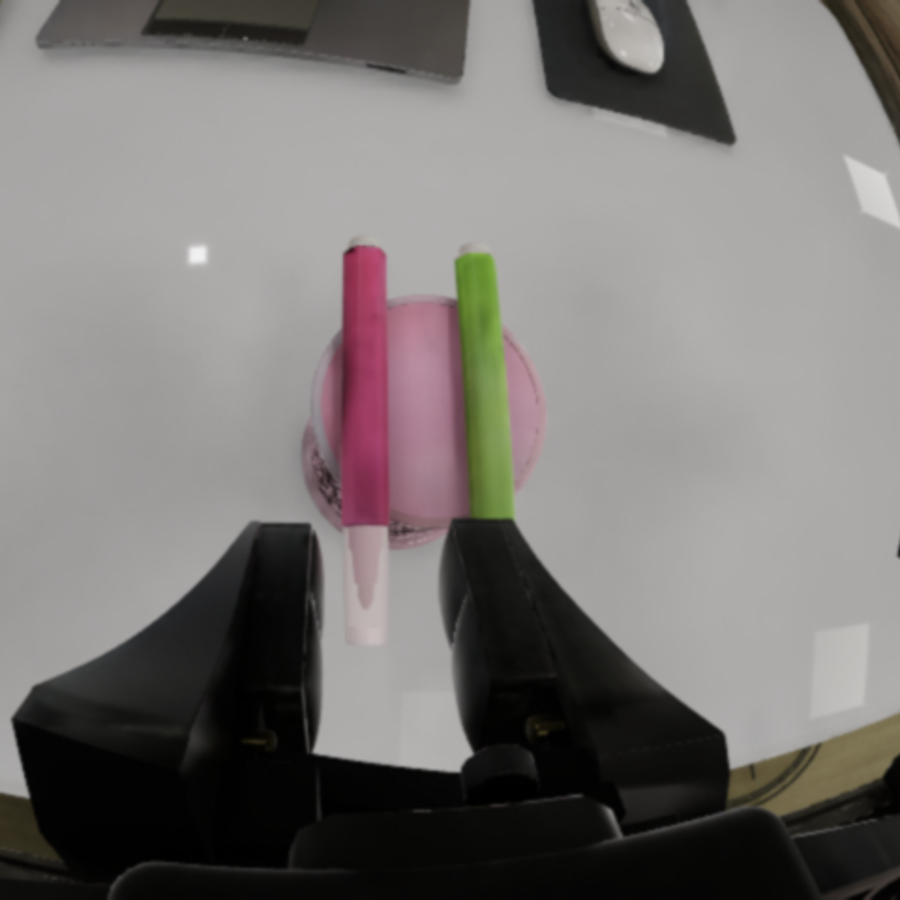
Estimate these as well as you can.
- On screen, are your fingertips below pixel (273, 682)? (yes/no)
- No.
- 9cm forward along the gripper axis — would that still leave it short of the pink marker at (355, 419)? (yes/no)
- No
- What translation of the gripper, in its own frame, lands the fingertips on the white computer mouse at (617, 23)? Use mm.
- You'd move 185mm to the right, 205mm up and 329mm forward.
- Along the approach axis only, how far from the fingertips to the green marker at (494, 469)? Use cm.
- Around 6.1cm to go.
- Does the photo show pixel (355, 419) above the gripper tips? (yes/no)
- Yes.
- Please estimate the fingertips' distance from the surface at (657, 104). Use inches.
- The fingertips are 16.3in from the surface at (657, 104).
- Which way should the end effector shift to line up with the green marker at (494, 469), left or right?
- Right.
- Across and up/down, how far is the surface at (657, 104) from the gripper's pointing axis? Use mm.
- The sideways and vertical offset from the gripper's axis to the surface at (657, 104) is 214mm to the right and 146mm up.
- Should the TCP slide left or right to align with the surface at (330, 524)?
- That's left.
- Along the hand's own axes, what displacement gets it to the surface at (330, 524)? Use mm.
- The fingertips will meet the surface at (330, 524) after a gripper-frame move of 16mm to the left, 76mm down and 140mm forward.
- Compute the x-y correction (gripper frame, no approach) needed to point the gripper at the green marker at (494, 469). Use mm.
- Move 37mm to the right and 11mm down.
